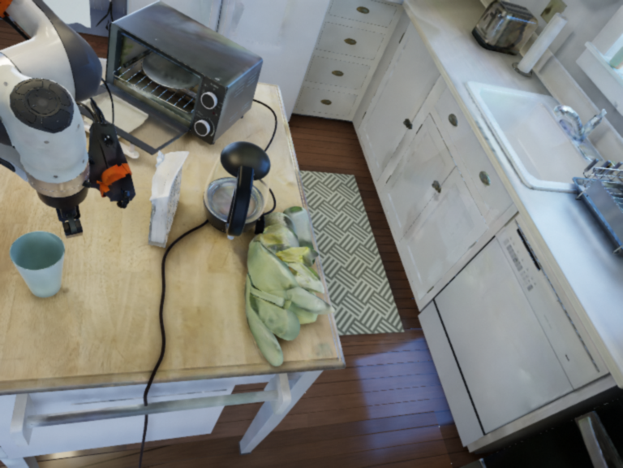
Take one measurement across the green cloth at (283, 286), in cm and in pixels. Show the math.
True span ≈ 18.7 cm
Edges: (245, 297), (319, 276)
Span in the image = √((319 − 245)² + (297 − 276)²) = 77 px
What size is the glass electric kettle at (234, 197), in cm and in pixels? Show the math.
True span ≈ 22.7 cm
Edges: (219, 228), (259, 147)
Span in the image = √((259 − 219)² + (228 − 147)²) = 90 px
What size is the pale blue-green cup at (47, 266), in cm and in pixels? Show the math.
True span ≈ 13.3 cm
Edges: (25, 233), (60, 287)
Span in the image = √((60 − 25)² + (287 − 233)²) = 64 px
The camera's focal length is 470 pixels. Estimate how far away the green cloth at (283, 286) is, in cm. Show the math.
Depth = focal length × true span / span in the image = 470 × 18.7 / 77 = 114.1 cm
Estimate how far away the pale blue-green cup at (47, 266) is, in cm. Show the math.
Depth = focal length × true span / span in the image = 470 × 13.3 / 64 = 97.7 cm
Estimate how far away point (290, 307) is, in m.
1.037
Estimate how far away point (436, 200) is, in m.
2.205
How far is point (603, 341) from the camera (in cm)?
135.6
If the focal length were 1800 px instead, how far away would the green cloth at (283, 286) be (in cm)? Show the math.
Depth = focal length × true span / span in the image = 1800 × 18.7 / 77 = 437.1 cm
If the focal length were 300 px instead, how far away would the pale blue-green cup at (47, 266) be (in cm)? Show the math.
Depth = focal length × true span / span in the image = 300 × 13.3 / 64 = 62.3 cm
